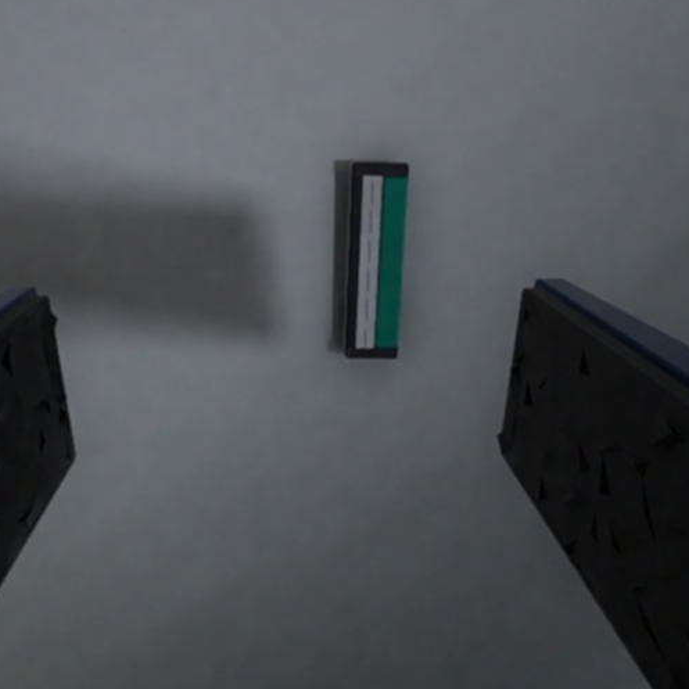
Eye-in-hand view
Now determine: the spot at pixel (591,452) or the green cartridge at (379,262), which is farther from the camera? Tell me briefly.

the green cartridge at (379,262)

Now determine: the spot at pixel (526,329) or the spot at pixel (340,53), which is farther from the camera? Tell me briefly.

the spot at pixel (340,53)

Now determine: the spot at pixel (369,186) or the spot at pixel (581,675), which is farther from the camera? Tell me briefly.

the spot at pixel (581,675)

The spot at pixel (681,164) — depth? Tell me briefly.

131 mm or so.

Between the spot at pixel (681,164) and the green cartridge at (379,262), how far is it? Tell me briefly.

~62 mm

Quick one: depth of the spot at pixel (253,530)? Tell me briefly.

I'd say 138 mm.

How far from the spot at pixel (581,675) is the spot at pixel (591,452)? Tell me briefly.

Roughly 120 mm.

